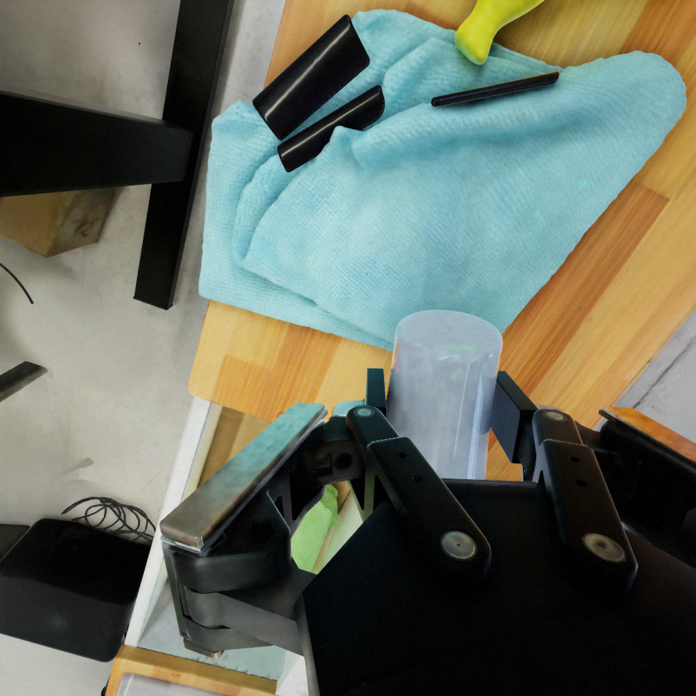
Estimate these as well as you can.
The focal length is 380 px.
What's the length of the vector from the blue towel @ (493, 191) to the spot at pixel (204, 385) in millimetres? 192
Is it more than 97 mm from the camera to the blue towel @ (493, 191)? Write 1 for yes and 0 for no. 1
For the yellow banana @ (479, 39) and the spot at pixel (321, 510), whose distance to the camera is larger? spot at pixel (321, 510)
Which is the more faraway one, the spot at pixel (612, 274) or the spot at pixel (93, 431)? spot at pixel (93, 431)
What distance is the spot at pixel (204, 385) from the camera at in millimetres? 237
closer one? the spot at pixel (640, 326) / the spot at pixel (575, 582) spot at pixel (575, 582)
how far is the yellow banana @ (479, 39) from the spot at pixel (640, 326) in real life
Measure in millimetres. 168
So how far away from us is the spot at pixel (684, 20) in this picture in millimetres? 157
